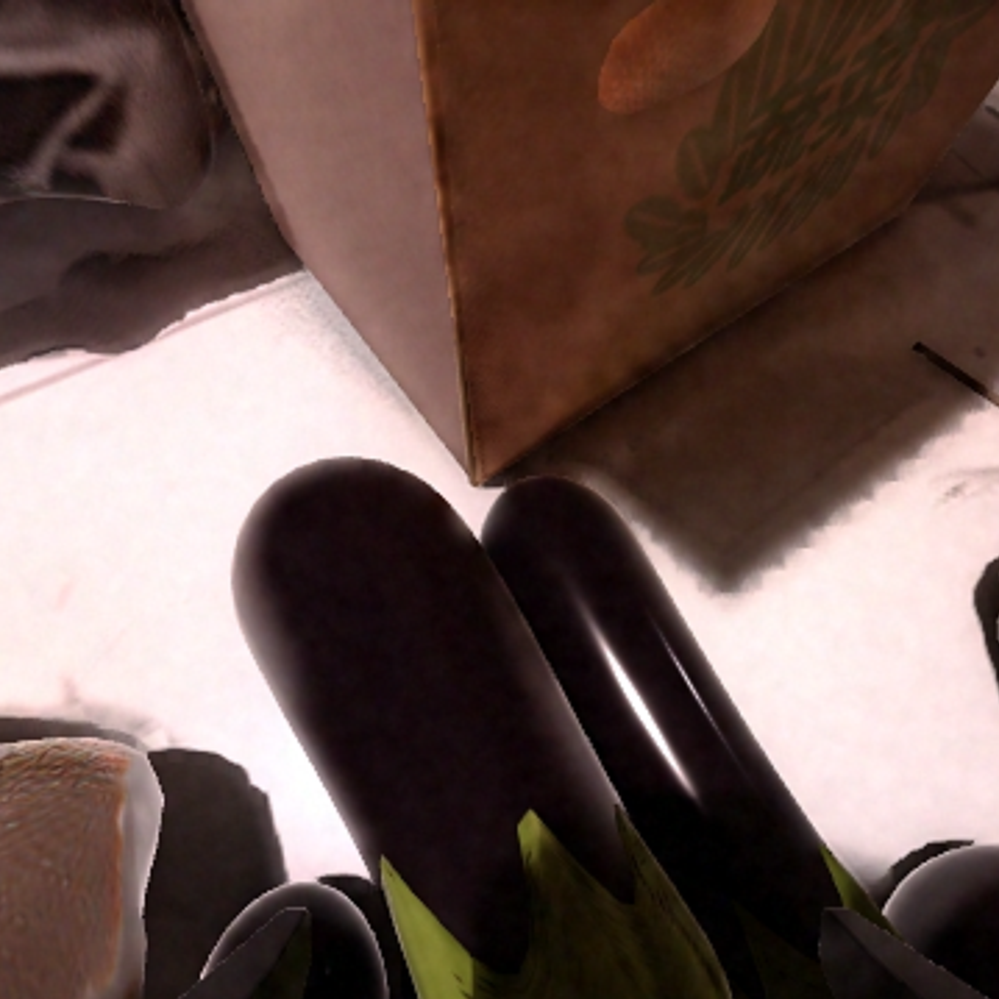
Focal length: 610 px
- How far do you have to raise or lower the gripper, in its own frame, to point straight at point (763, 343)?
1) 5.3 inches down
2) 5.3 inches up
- 2
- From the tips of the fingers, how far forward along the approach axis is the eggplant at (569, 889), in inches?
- 0.3 inches
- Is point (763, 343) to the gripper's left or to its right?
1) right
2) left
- 1
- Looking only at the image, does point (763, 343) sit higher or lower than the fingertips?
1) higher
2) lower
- 1
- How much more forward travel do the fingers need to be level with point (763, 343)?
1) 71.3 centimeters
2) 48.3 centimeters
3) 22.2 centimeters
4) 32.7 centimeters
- 3
